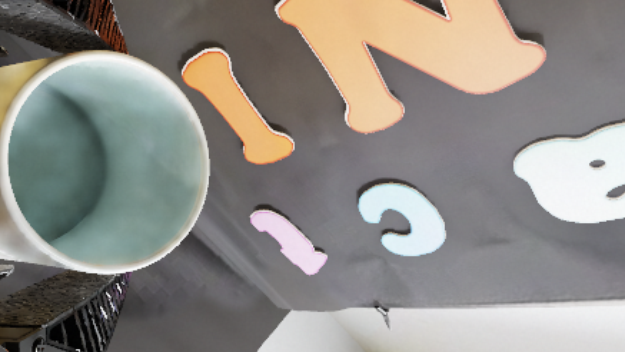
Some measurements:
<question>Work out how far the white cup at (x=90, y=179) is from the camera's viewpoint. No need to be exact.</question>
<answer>22 cm</answer>
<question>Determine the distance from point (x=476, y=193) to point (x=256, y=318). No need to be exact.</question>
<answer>110 cm</answer>
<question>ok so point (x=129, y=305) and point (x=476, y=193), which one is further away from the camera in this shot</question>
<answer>point (x=129, y=305)</answer>
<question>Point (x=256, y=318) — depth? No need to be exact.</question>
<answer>166 cm</answer>
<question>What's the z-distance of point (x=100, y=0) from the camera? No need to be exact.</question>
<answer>15 cm</answer>
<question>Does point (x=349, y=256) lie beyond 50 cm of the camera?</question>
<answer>yes</answer>
